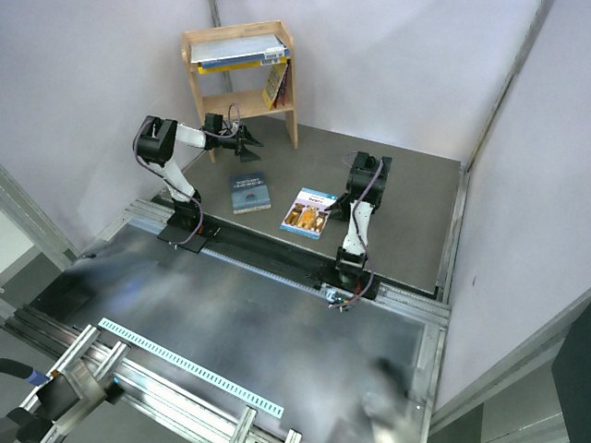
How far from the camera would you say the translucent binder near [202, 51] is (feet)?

4.0

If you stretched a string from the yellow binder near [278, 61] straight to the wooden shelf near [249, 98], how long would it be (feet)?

1.0

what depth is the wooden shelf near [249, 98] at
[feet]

4.8

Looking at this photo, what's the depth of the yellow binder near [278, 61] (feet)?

3.9

